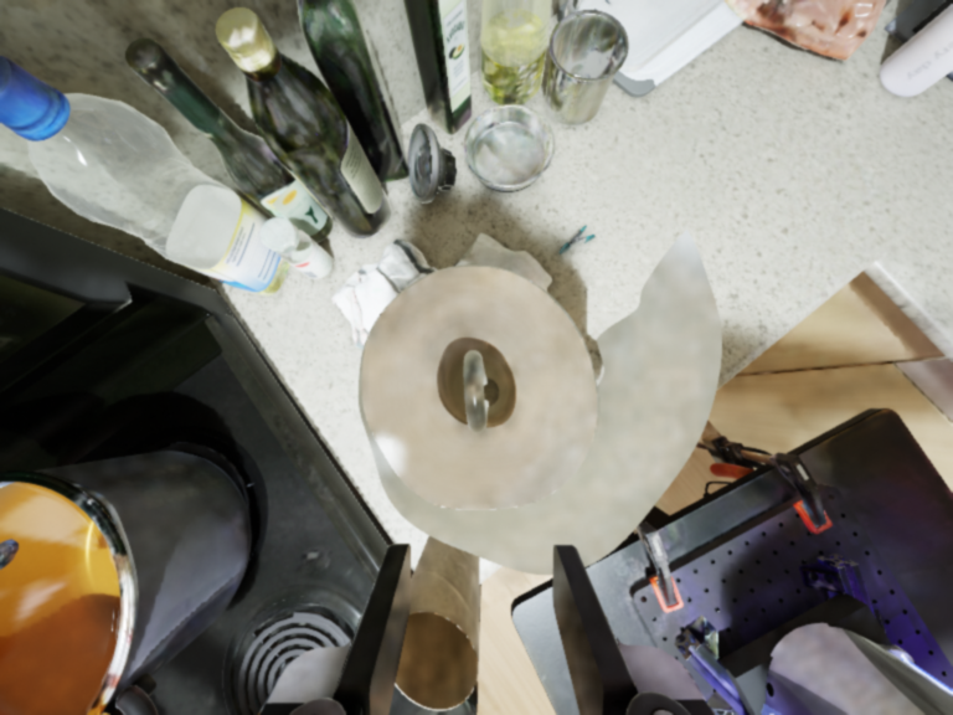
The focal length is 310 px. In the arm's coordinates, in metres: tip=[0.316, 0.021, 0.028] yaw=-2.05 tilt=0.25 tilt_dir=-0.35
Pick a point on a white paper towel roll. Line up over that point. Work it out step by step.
White paper towel roll: at (577, 485)
Going straight down, the gripper lands at: (484, 506)
Offset right in the picture ≈ 0.070 m
Offset up in the picture ≈ -0.016 m (measured parallel to the ground, though from here the point appears above the landing spot)
Picture right, in the arm's axes = (cos(yaw), sin(yaw)) = (cos(-2.05), sin(-2.05)) = (-0.461, -0.887)
Picture up, in the arm's axes = (-sin(yaw), cos(yaw)) = (0.887, -0.461)
Move = offset right × picture right + offset up × picture up = 0.070 × (-0.461, -0.887) + (-0.016) × (0.887, -0.461) = (-0.046, -0.055) m
Goal = tip + move = (0.316, 0.021) + (-0.046, -0.055) = (0.270, -0.034) m
Distance to move = √((-0.046)² + (-0.055)²) = 0.072 m
Lined up before moving (within 0.02 m)? 0.072 ≥ 0.02, so no
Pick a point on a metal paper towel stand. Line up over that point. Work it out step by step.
Metal paper towel stand: at (470, 366)
Going straight down, the gripper lands at: (484, 506)
Offset right in the picture ≈ -0.006 m
Offset up in the picture ≈ 0.066 m
Picture right, in the arm's axes = (cos(yaw), sin(yaw)) = (cos(-2.05), sin(-2.05)) = (-0.461, -0.887)
Picture up, in the arm's axes = (-sin(yaw), cos(yaw)) = (0.887, -0.461)
Move = offset right × picture right + offset up × picture up = -0.006 × (-0.461, -0.887) + 0.066 × (0.887, -0.461) = (0.061, -0.025) m
Goal = tip + move = (0.316, 0.021) + (0.061, -0.025) = (0.377, -0.004) m
Distance to move = √(0.061² + (-0.025)²) = 0.066 m
Lined up before moving (within 0.02 m)? 0.066 ≥ 0.02, so no
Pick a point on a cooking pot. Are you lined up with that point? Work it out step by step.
Cooking pot: at (209, 556)
Going straight down, the gripper lands at: (484, 506)
Offset right in the picture ≈ -0.277 m
Offset up in the picture ≈ -0.107 m
Picture right, in the arm's axes = (cos(yaw), sin(yaw)) = (cos(-2.05), sin(-2.05)) = (-0.461, -0.887)
Picture up, in the arm's axes = (-sin(yaw), cos(yaw)) = (0.887, -0.461)
Move = offset right × picture right + offset up × picture up = -0.277 × (-0.461, -0.887) + (-0.107) × (0.887, -0.461) = (0.033, 0.295) m
Goal = tip + move = (0.316, 0.021) + (0.033, 0.295) = (0.349, 0.316) m
Distance to move = √(0.033² + 0.295²) = 0.297 m
Lined up (within 0.02 m)? 0.297 ≥ 0.02, so no
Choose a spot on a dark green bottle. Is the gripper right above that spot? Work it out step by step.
Dark green bottle: at (333, 152)
Going straight down, the gripper lands at: (484, 506)
Offset right in the picture ≈ -0.154 m
Offset up in the picture ≈ 0.300 m
Picture right, in the arm's axes = (cos(yaw), sin(yaw)) = (cos(-2.05), sin(-2.05)) = (-0.461, -0.887)
Picture up, in the arm's axes = (-sin(yaw), cos(yaw)) = (0.887, -0.461)
Move = offset right × picture right + offset up × picture up = -0.154 × (-0.461, -0.887) + 0.300 × (0.887, -0.461) = (0.337, -0.002) m
Goal = tip + move = (0.316, 0.021) + (0.337, -0.002) = (0.653, 0.019) m
Distance to move = √(0.337² + (-0.002)²) = 0.337 m
Lined up (within 0.02 m)? 0.337 ≥ 0.02, so no
